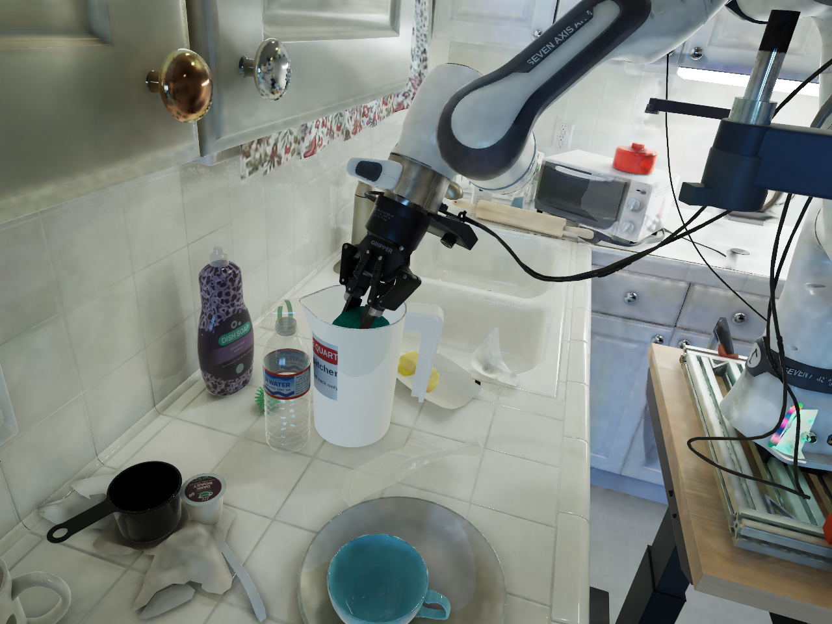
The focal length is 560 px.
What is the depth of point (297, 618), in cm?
57.1
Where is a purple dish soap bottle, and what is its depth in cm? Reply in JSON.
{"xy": [235, 333], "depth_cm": 83.9}
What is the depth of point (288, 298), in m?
1.171
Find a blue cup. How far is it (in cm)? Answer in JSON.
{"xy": [375, 587], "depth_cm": 59.9}
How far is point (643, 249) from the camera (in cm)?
164.7
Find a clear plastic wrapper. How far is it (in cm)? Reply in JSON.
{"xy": [411, 456], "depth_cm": 78.5}
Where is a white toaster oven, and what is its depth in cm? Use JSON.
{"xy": [608, 190], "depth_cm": 164.2}
